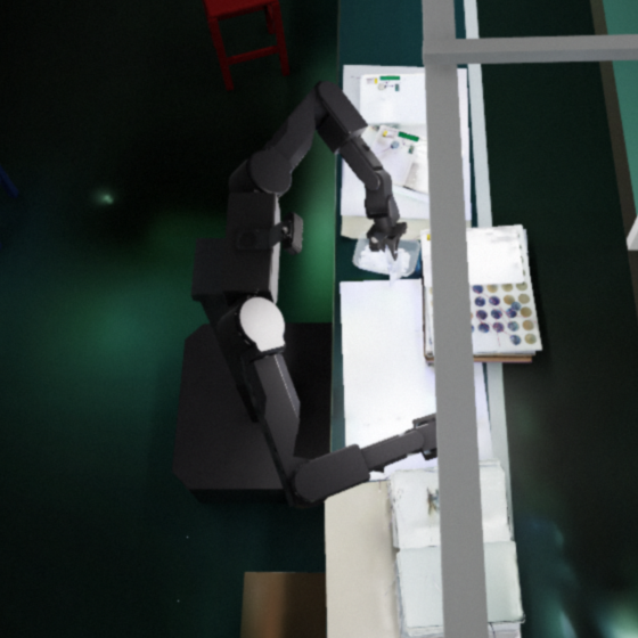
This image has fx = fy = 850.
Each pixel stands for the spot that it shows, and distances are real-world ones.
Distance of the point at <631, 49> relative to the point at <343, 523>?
Approx. 1.34 metres.
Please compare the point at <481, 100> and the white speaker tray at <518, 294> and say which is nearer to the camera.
The white speaker tray at <518, 294>.
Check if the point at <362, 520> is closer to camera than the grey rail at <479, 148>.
Yes.
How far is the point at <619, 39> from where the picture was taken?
Approx. 1.79 metres.
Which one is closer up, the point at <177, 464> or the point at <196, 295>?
The point at <196, 295>.
